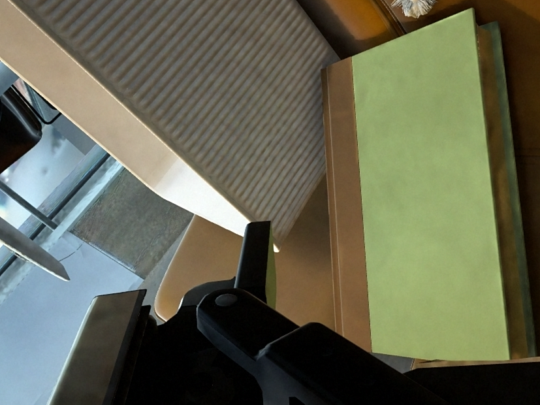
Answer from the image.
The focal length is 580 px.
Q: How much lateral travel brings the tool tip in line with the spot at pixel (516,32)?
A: It's 10.5 cm right.
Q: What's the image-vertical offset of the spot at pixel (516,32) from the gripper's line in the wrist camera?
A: That's 3.0 cm up, gripper frame.
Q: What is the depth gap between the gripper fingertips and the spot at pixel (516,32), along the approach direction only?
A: About 22.6 cm along the axis.
